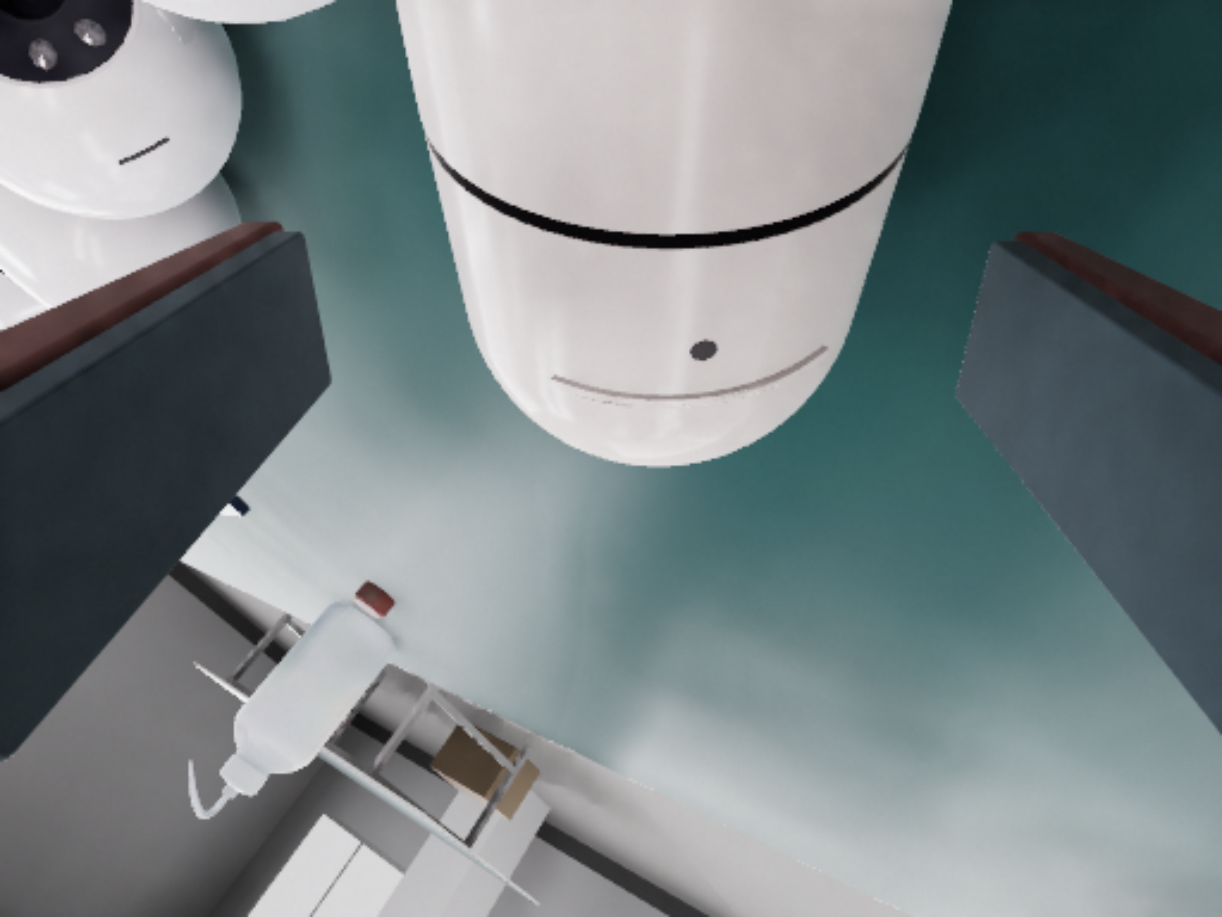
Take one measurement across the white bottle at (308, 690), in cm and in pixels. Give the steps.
Actual size: about 7.1 cm
Opposite edges: (277, 665), (343, 718)
Apparent size = sqrt((343 - 277)^2 + (718 - 665)^2) = 85 px
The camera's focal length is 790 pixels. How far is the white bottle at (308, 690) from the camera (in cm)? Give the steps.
Depth = focal length * actual size / apparent size = 790 * 7.1 / 85 = 66.0 cm
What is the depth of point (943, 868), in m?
0.381
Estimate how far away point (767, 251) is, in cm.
9.1
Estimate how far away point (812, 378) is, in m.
0.119
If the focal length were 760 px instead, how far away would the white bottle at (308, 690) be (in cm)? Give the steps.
Depth = focal length * actual size / apparent size = 760 * 7.1 / 85 = 63.5 cm
